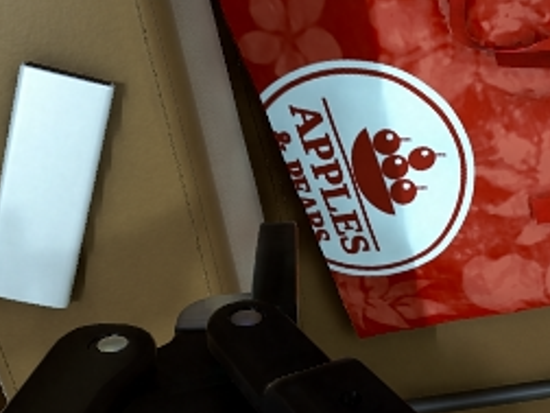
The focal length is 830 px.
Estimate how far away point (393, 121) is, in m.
0.530
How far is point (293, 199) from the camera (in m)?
0.596
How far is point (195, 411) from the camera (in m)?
0.115
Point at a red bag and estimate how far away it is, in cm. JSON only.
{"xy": [420, 103], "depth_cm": 52.4}
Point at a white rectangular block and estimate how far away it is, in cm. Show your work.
Position in the image: (33, 237)
Edges: (0, 176), (91, 194)
Span in the image = √((91 − 0)² + (194 − 176)²) = 93 px
Real span ≈ 3.3 cm
Depth = focal length × real span / span in the image = 830 × 3.3 / 93 = 29.5 cm
